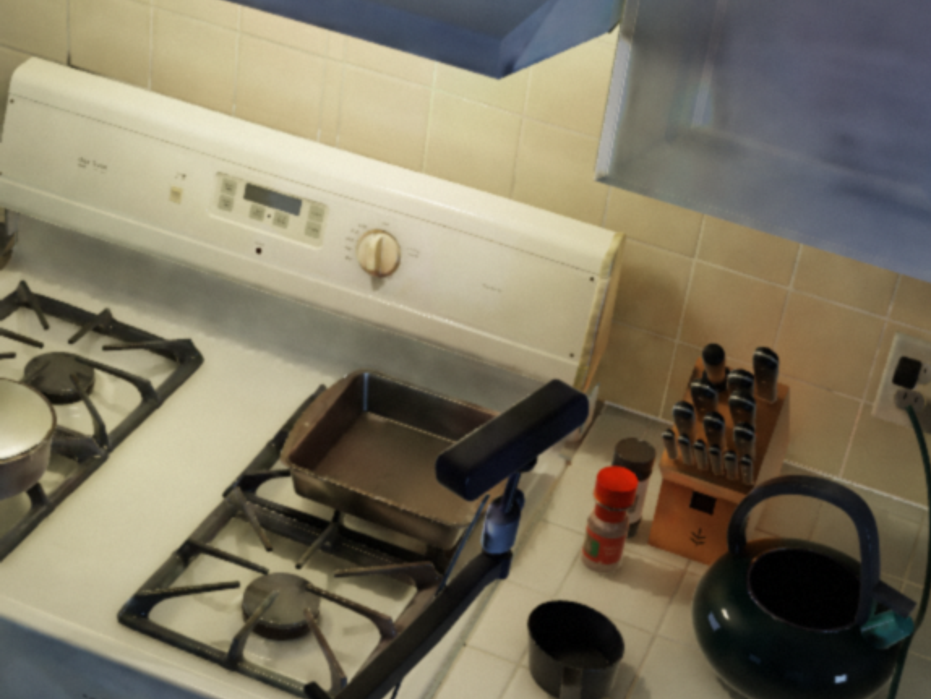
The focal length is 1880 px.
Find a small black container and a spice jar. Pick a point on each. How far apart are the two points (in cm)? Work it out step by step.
Small black container: pixel (583, 664), depth ~ 187.9 cm
Spice jar: pixel (597, 539), depth ~ 197.1 cm
Offset in the image plane ~ 11.9 cm
Depth offset = 197.1 - 187.9 = 9.2 cm
Distance = sqrt(offset in the image plane**2 + depth offset**2) = sqrt(11.9**2 + 9.2**2) = 15.0 cm
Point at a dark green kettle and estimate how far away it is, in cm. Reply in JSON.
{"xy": [798, 591], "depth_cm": 200.0}
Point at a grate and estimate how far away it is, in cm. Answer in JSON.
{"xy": [148, 396], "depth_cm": 214.3}
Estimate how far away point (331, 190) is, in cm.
211.4
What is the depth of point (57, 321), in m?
2.274
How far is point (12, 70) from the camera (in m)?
2.316
